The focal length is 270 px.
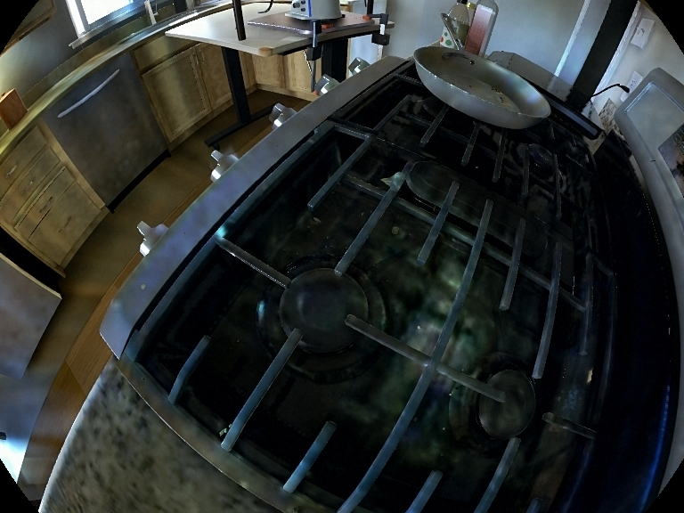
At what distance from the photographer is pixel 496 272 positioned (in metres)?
0.292

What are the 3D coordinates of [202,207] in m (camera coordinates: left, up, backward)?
(0.150, 0.053, -0.266)

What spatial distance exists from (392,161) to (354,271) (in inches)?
7.27

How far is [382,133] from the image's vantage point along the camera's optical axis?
40.8 cm

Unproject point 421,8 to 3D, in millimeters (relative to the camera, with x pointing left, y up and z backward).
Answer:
(-573, 1784, -1334)

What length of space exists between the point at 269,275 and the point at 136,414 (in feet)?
0.633

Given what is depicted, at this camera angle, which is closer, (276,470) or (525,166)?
(276,470)

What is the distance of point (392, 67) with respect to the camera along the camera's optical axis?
462 millimetres

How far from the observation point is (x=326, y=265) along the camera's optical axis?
0.923 ft

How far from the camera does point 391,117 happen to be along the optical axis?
339 millimetres

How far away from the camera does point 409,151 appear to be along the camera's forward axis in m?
0.384

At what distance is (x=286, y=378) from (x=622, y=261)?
0.479m

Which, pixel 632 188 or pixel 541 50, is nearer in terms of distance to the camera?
pixel 632 188

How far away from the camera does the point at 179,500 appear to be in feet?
0.462

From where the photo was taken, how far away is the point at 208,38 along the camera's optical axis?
70.6 cm

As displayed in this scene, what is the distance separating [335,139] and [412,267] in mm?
199

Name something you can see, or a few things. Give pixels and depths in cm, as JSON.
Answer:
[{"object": "stovetop", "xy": [348, 110], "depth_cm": 34.5}, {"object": "stove knob", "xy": [150, 240], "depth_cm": 24.6}, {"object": "silver frying pan", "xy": [503, 102], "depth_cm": 40.6}]

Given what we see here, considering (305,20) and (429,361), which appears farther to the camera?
(305,20)
